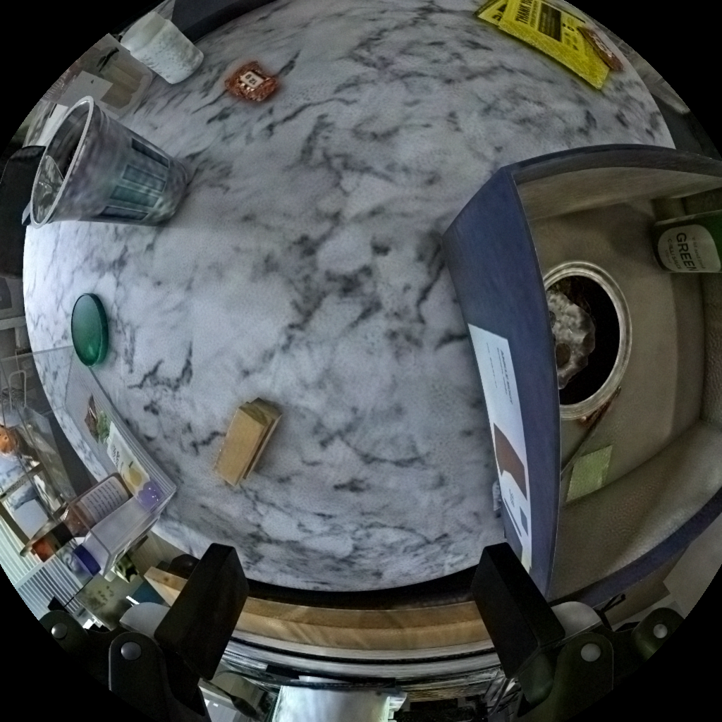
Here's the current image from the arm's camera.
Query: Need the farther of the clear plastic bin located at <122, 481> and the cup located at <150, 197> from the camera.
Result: clear plastic bin
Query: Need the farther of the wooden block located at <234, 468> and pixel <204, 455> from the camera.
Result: pixel <204, 455>
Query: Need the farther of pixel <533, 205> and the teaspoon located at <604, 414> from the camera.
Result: teaspoon located at <604, 414>
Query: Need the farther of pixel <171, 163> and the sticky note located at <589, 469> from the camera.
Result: sticky note located at <589, 469>
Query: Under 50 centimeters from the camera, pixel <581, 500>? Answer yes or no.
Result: yes
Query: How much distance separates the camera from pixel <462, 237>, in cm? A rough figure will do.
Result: 12
